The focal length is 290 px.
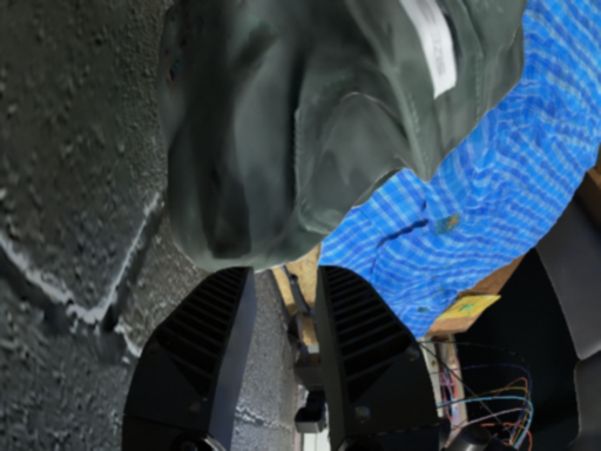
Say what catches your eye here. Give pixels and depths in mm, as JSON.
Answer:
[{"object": "yellow rectangular panel", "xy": [464, 305], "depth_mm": 504}, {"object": "black handled folding razor", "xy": [297, 291], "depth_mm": 454}]

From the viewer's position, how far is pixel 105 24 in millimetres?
101

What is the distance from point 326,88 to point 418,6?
4.5 cm

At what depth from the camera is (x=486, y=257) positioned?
13.77 inches

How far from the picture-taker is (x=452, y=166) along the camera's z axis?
9.39 inches

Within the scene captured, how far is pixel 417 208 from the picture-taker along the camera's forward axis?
0.321m

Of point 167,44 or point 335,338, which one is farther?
point 167,44

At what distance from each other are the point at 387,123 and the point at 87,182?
5.44 inches

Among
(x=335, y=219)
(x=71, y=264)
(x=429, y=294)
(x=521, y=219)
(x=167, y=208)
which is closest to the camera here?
(x=71, y=264)

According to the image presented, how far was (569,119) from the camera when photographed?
0.181m

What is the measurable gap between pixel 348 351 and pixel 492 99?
0.129 m

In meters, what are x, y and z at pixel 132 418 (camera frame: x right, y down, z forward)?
(-0.039, 0.045, 0.047)

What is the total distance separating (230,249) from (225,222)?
12 millimetres

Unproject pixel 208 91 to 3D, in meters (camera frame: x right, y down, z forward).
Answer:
(-0.034, -0.050, 0.094)

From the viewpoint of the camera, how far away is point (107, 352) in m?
0.108

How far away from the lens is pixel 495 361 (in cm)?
83.2

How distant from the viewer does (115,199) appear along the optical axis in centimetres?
12.6

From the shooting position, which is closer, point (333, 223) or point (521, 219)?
point (333, 223)
